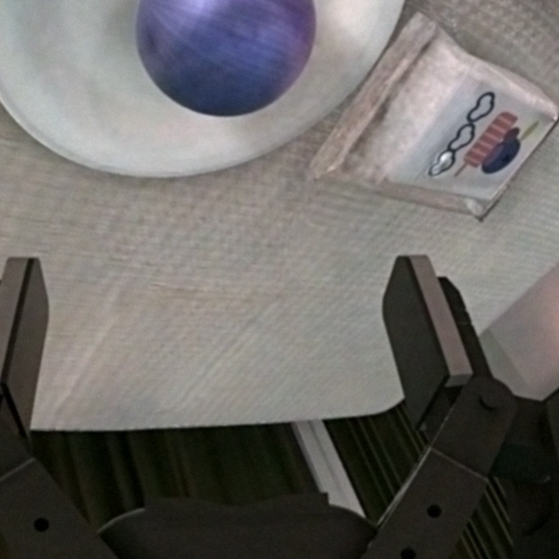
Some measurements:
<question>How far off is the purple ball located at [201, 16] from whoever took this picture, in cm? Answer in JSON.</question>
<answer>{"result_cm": 16.6}</answer>
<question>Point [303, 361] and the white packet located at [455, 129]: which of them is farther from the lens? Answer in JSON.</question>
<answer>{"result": "point [303, 361]"}</answer>
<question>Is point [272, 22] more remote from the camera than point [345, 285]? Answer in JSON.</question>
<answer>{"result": false}</answer>
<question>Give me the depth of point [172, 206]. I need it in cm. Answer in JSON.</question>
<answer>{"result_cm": 30.4}</answer>
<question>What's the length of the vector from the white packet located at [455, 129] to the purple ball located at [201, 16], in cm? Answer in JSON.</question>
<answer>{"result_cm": 17.4}</answer>
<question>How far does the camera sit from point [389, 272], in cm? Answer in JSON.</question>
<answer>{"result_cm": 45.2}</answer>
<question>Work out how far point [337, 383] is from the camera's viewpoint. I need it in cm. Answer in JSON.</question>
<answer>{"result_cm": 59.0}</answer>
